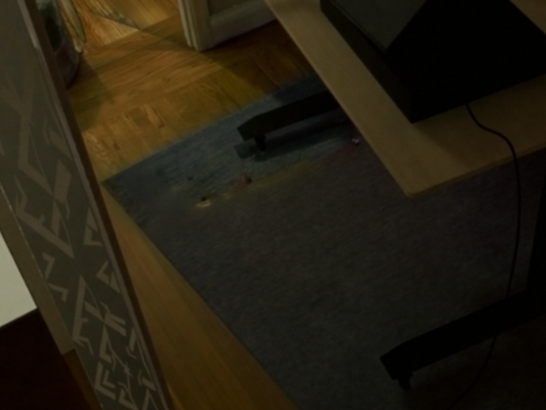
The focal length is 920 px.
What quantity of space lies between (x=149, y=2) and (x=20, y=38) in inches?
113.28

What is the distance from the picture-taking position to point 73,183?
127.4 centimetres

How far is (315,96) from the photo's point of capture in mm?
3257

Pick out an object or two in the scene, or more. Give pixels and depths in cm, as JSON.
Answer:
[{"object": "laptop", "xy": [413, 5], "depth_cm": 201.8}]

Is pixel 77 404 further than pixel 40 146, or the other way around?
pixel 77 404

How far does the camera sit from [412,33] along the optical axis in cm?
207.1

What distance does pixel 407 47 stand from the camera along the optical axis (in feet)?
6.774

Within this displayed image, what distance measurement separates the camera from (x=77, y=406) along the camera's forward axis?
262.6cm

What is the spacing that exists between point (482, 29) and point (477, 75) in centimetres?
14.1

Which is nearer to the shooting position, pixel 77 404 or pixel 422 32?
pixel 422 32

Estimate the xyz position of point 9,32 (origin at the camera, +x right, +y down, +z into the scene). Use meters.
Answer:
(-0.312, -0.204, 1.098)

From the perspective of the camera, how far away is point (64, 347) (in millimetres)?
2733

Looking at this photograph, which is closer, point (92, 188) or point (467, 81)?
point (92, 188)

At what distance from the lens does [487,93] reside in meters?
2.055

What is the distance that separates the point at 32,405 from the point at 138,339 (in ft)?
3.971

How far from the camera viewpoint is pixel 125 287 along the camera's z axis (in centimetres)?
140.2

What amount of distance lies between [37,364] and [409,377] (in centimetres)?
109.0

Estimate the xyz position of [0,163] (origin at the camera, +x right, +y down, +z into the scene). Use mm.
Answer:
(-350, -53, 1186)
